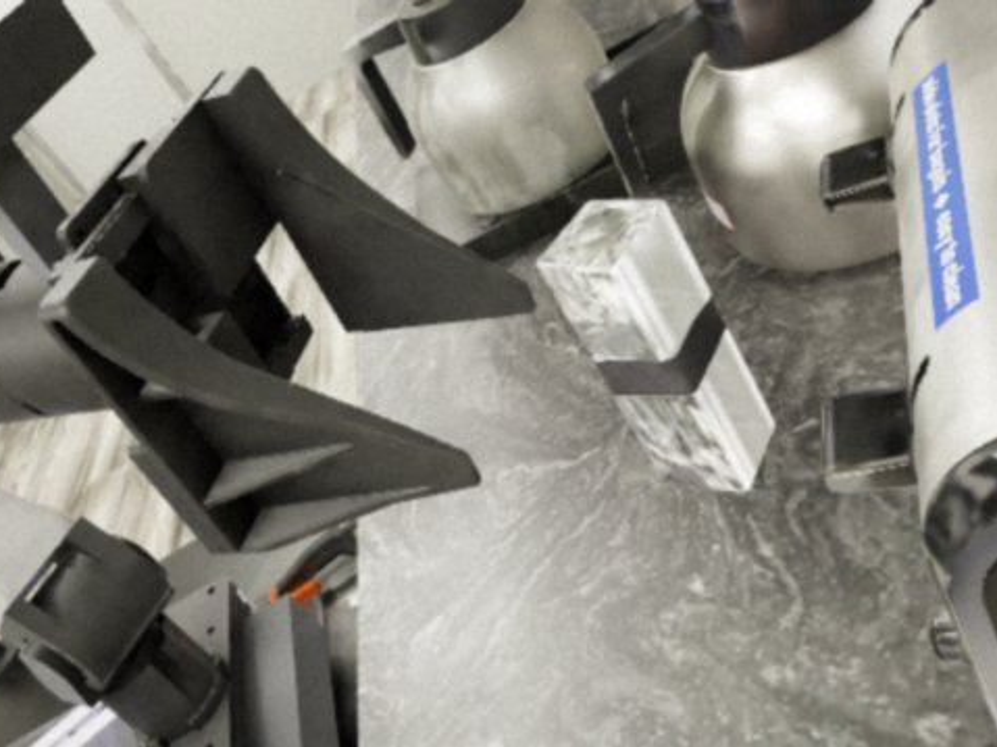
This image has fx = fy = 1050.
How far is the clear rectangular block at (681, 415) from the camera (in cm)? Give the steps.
Real size ≈ 6.2 cm
Opposite edges: (639, 437), (753, 380)
Size in pixels = √((753 − 639)² + (437 − 380)²) = 127 px
Depth = focal length × real size / size in pixels = 1050 × 6.2 / 127 = 51.3 cm
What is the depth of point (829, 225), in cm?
57.5
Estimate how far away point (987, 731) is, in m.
0.378
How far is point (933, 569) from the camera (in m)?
0.261
